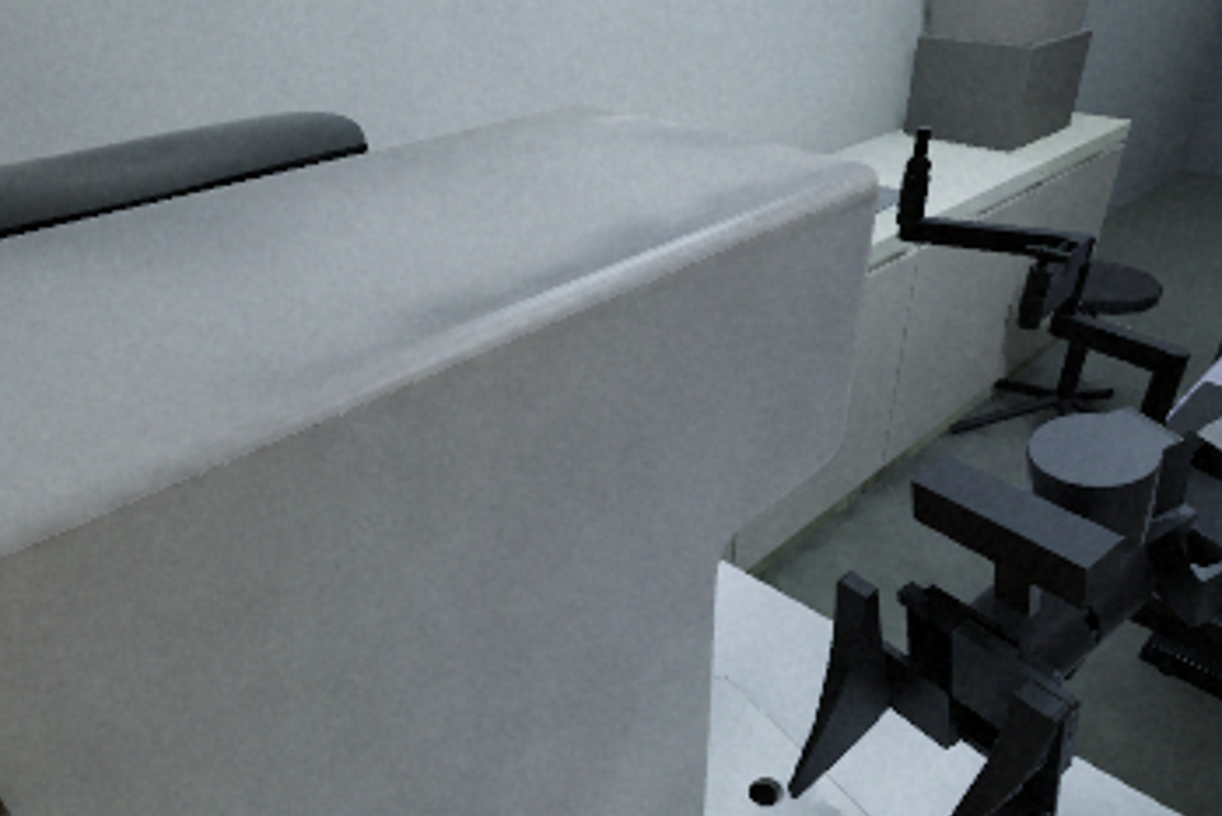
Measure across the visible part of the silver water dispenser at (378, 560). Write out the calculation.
Real span ≈ 31.9 cm
Opposite edges: (6, 805), (871, 238)
Apparent span = √((871 - 6)² + (805 - 238)²) = 1034 px
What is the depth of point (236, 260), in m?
0.270
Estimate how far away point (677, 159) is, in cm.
35.2
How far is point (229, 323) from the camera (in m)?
0.233
